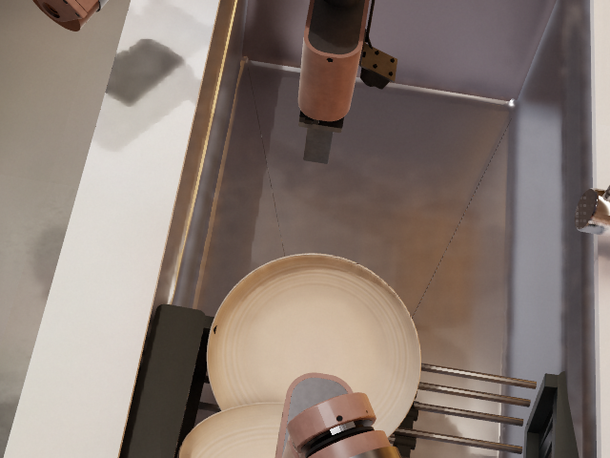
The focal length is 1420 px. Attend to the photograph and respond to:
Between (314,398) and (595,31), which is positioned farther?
(595,31)

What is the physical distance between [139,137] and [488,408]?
1.525ft

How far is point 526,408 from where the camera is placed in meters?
1.414

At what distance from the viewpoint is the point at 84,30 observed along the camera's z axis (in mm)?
2624

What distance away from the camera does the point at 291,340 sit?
1286 millimetres

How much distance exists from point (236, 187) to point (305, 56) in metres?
0.498

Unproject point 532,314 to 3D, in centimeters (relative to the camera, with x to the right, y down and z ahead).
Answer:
(23.4, 8.8, 146.6)

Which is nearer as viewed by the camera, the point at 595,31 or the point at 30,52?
the point at 595,31

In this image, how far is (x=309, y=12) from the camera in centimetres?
116.1

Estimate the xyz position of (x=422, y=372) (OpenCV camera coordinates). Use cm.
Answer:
(12.5, 15.3, 151.0)

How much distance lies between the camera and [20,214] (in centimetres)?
234.9

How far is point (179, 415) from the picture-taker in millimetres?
1207

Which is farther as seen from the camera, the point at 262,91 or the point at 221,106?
the point at 262,91

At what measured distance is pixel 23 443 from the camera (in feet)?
3.774

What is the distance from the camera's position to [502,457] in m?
1.454

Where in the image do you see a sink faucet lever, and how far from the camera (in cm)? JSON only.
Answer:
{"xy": [597, 208], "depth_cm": 128.6}

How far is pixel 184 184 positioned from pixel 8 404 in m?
0.878

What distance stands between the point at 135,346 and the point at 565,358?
0.396 metres
